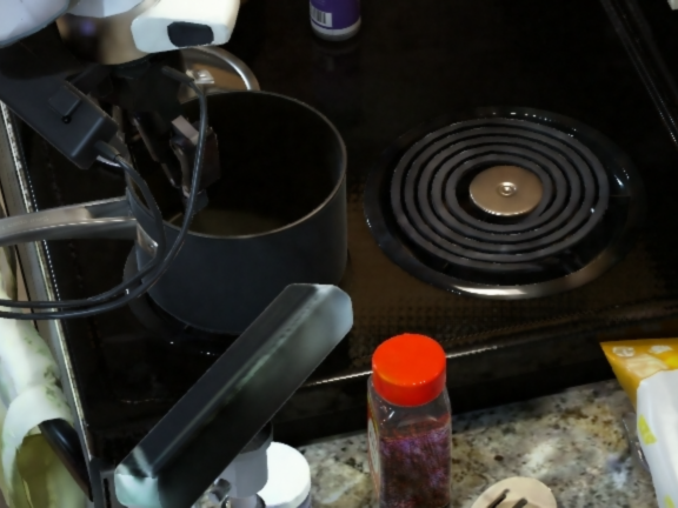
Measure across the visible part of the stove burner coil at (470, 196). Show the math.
Actual span ≈ 18.2 cm
Edges: (391, 197), (609, 195)
Span in the image = √((609 − 391)² + (197 − 195)²) = 218 px
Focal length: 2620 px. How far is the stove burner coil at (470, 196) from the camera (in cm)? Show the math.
Distance = focal length × actual span ÷ span in the image = 2620 × 18.2 ÷ 218 = 218.7 cm
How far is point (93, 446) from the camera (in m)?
2.04
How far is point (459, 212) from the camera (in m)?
2.17
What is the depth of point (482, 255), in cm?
213.6
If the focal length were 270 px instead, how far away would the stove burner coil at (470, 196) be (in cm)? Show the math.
Distance = focal length × actual span ÷ span in the image = 270 × 18.2 ÷ 218 = 22.5 cm
